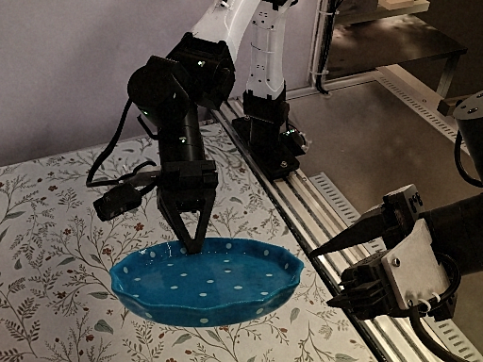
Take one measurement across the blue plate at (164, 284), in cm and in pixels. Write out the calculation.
Real size ≈ 18.2 cm
Edge pixels: (111, 289), (300, 275)
Apparent size = √((300 - 111)² + (289 - 275)²) = 190 px
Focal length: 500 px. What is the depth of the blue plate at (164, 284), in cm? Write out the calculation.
Distance from the camera = focal length · real size / apparent size = 500 · 18.2 / 190 = 47.9 cm
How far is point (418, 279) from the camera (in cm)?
33.6
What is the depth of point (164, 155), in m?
0.626
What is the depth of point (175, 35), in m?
1.083
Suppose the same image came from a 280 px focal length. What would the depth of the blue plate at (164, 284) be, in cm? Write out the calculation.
Distance from the camera = focal length · real size / apparent size = 280 · 18.2 / 190 = 26.8 cm
